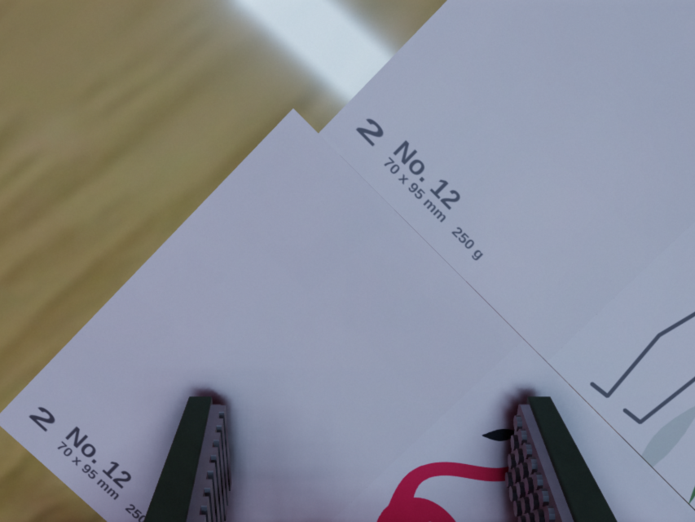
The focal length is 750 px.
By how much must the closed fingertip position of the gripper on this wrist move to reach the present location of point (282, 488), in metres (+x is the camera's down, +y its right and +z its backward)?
(0.013, -0.019, -0.004)

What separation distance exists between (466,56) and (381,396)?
7.4 centimetres

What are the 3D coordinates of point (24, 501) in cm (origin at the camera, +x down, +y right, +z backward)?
(5.4, -7.3, -16.6)

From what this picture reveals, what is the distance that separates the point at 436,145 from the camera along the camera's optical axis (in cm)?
15.6

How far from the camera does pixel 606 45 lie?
15.4 centimetres

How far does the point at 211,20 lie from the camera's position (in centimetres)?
15.2

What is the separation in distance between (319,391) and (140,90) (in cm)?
7.4

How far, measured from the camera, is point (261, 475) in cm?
16.6

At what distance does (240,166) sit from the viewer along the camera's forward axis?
15.6 centimetres

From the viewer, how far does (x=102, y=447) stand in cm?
16.4

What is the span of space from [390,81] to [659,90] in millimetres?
55

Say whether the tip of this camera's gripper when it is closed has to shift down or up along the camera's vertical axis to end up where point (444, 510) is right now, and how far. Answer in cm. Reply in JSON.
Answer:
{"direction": "down", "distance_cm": 1.9}

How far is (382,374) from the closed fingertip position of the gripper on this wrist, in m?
0.013

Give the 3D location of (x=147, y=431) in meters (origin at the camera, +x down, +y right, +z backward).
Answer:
(0.037, -0.044, -0.164)

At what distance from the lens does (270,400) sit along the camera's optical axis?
0.164 m

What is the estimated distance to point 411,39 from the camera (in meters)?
0.153

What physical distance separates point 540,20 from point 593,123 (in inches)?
0.93

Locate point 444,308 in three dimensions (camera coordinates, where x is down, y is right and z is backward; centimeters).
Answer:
(1.0, 2.1, -16.2)

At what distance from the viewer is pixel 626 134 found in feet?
0.516

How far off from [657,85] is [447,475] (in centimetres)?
9.4

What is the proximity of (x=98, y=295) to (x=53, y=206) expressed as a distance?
2.1 centimetres

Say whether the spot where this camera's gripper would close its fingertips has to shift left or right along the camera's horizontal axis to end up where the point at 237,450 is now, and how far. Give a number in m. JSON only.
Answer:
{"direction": "left", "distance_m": 0.029}
